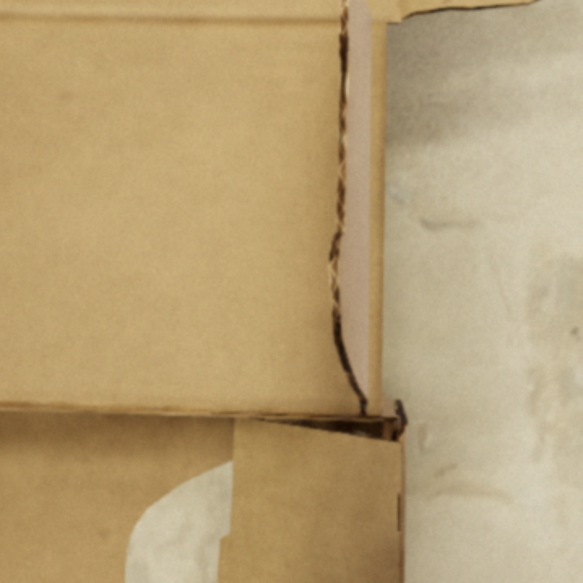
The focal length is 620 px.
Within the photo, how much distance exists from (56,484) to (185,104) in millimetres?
120

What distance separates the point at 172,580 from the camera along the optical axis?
191 millimetres

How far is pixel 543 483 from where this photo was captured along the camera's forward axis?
181mm

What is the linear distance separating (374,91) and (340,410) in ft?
0.240

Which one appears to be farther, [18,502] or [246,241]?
[18,502]

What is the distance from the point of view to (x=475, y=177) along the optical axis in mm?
188

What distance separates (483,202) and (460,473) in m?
0.082

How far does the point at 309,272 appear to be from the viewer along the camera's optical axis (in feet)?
0.461

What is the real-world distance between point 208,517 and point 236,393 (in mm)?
67

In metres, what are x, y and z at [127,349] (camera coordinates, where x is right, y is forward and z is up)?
(-0.036, 0.144, -0.013)

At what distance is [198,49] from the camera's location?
0.146 meters

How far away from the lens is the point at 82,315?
0.146 meters

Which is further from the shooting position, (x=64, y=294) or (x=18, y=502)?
(x=18, y=502)

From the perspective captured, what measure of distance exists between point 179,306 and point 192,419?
0.197ft

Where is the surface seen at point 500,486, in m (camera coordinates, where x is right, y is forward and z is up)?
(0.062, 0.182, -0.058)

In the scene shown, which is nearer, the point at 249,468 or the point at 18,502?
the point at 249,468

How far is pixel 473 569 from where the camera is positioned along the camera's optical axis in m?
0.182

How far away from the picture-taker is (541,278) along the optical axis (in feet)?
0.604

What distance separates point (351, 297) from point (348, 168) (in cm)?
2.1

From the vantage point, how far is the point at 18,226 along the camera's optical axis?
14.8cm

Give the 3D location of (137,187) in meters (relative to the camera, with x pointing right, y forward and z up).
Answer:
(-0.035, 0.146, 0.024)
